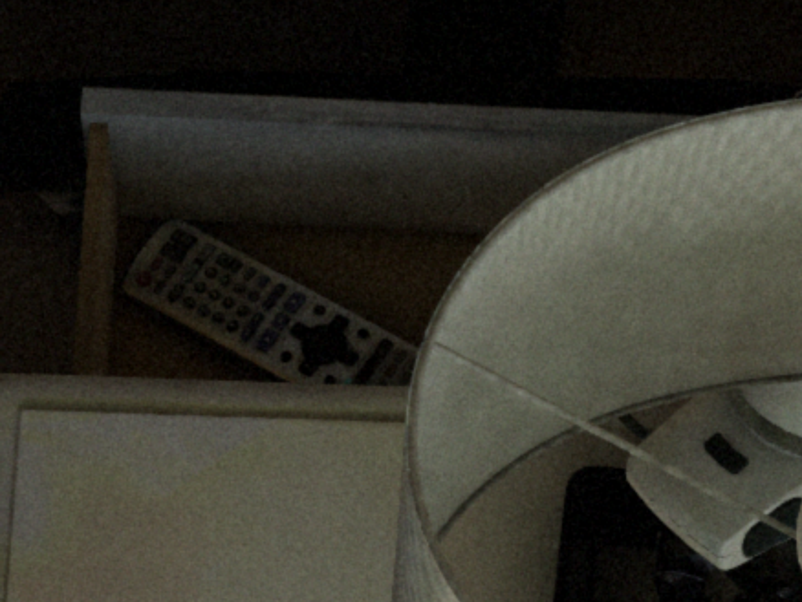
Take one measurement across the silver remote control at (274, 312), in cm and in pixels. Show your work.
Physical span ≈ 5.1 cm
Endpoints: (248, 362), (292, 280)
Span in the image = √((292 - 248)² + (362 - 280)²) = 93 px
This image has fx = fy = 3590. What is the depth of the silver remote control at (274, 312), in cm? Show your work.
Depth = focal length · physical span / span in the image = 3590 · 5.1 / 93 = 196.9 cm
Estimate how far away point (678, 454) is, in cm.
146.1
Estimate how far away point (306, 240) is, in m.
1.935
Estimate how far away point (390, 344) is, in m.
1.883
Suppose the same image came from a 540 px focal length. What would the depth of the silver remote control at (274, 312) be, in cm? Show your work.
Depth = focal length · physical span / span in the image = 540 · 5.1 / 93 = 29.6 cm
